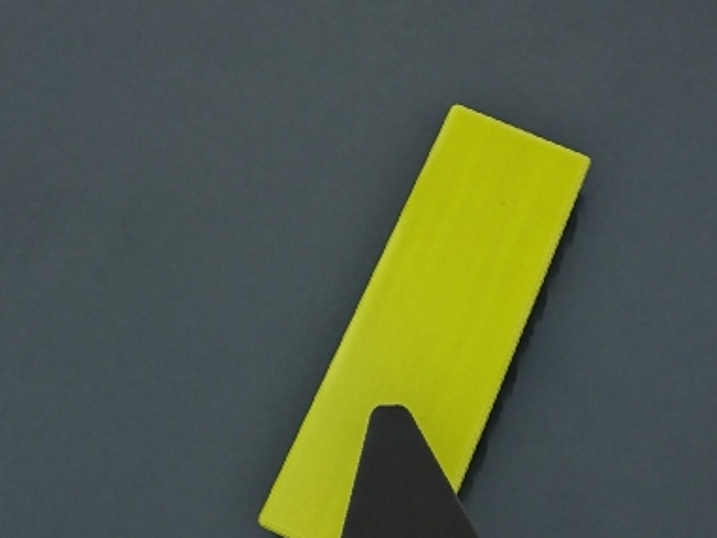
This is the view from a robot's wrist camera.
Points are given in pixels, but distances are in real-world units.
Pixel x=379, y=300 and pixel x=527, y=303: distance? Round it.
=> About 3 centimetres.
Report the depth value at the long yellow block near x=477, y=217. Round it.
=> About 16 centimetres.
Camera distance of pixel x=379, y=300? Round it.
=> About 15 centimetres.
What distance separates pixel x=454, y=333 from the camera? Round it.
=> About 15 centimetres.
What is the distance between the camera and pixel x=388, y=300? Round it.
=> About 15 centimetres.
